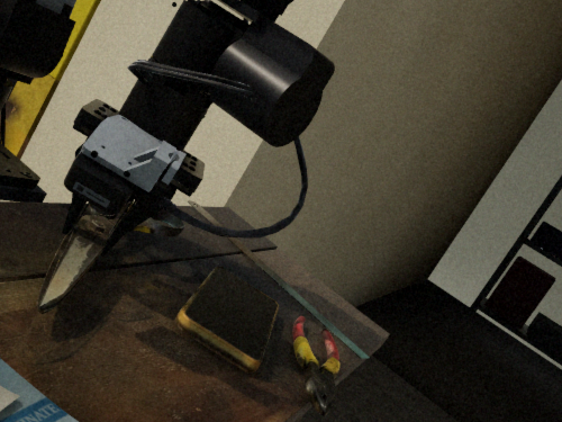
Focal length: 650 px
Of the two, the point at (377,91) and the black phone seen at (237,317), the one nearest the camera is the black phone seen at (237,317).
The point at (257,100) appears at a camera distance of 433 mm.
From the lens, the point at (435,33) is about 1409 mm away.
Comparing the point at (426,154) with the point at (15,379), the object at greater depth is the point at (426,154).
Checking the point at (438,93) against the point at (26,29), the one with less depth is the point at (26,29).
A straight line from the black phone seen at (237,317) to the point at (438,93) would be 1295 mm long.
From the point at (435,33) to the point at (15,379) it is 1253 mm.
